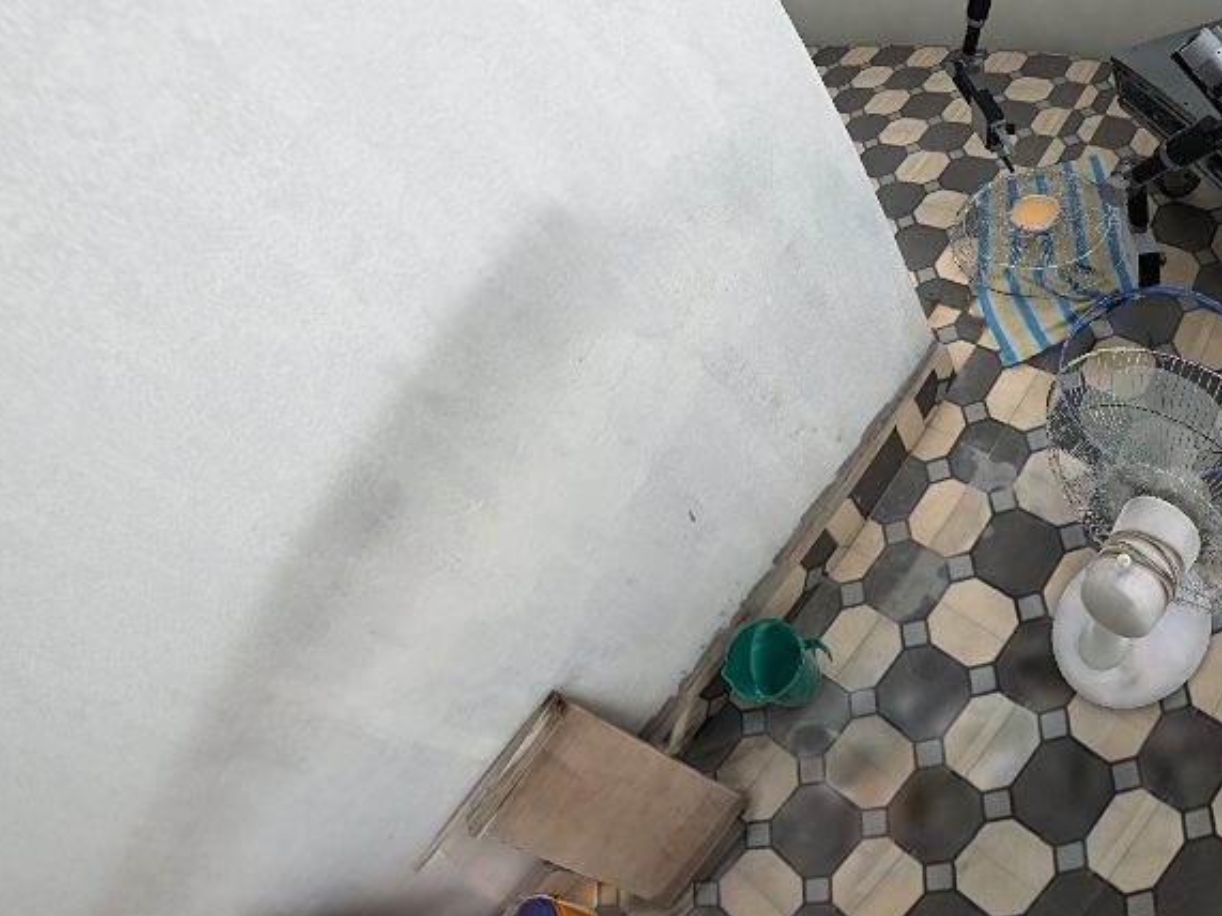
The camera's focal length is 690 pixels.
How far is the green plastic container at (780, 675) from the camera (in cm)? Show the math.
Physical span ≈ 13.8 cm
Edge pixels: (756, 701), (793, 627)
Span in the image = √((793 − 756)² + (701 − 627)²) = 83 px
Distance = focal length × physical span ÷ span in the image = 690 × 13.8 ÷ 83 = 114.7 cm
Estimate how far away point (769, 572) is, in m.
1.207
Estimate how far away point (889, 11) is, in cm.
189.0
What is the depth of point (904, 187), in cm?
165.8
